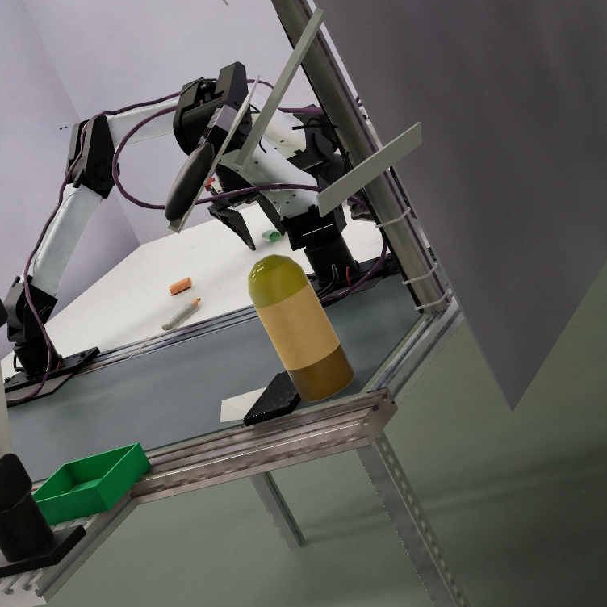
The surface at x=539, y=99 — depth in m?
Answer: 2.62
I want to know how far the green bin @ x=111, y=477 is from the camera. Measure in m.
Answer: 2.14
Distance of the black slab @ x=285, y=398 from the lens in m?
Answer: 2.15
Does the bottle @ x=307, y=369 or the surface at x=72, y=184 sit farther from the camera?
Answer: surface at x=72, y=184
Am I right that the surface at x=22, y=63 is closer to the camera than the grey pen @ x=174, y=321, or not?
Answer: no
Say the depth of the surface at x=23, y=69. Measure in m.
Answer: 3.54
